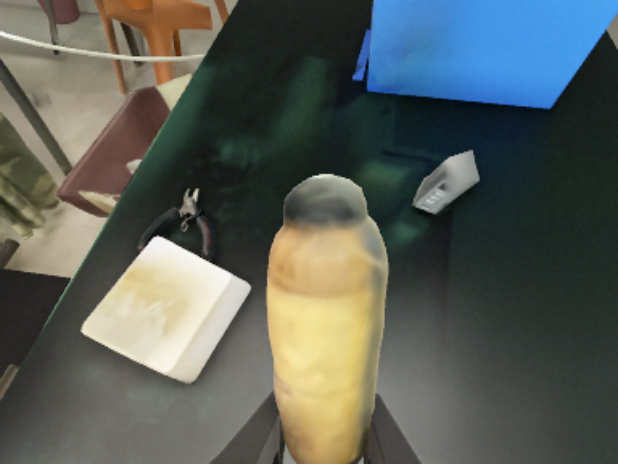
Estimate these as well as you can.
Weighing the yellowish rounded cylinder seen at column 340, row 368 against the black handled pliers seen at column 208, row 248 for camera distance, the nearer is the yellowish rounded cylinder.
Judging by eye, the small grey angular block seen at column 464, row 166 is 38 cm from the camera.
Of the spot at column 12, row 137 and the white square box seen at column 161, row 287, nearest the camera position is the white square box seen at column 161, row 287.
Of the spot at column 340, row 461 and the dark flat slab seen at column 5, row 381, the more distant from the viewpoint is the dark flat slab seen at column 5, row 381.
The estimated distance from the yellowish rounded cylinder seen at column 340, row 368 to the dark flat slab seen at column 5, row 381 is 31 cm.
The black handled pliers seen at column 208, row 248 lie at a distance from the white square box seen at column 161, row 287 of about 6 cm.
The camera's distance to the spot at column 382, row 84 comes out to 47 cm.
